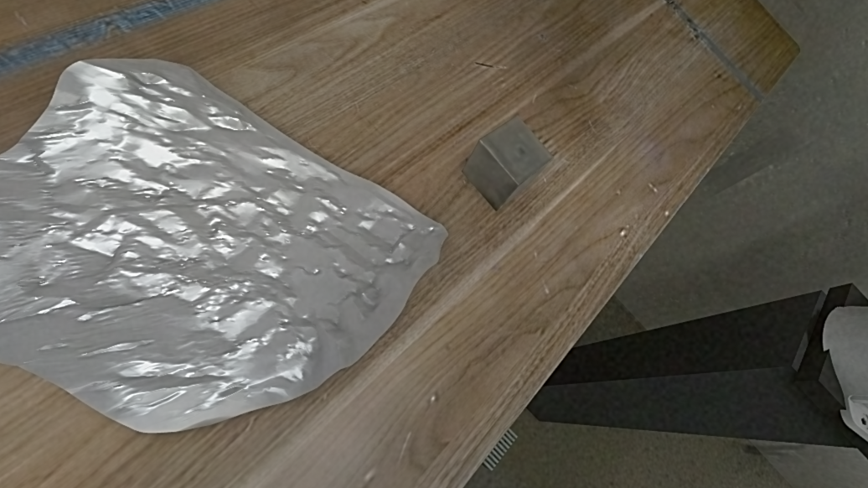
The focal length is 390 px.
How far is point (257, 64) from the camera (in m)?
0.350
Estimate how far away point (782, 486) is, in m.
1.461
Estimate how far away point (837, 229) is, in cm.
84.7
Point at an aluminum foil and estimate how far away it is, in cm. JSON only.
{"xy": [235, 232], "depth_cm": 29.7}
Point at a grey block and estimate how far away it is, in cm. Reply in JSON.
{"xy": [505, 163], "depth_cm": 34.2}
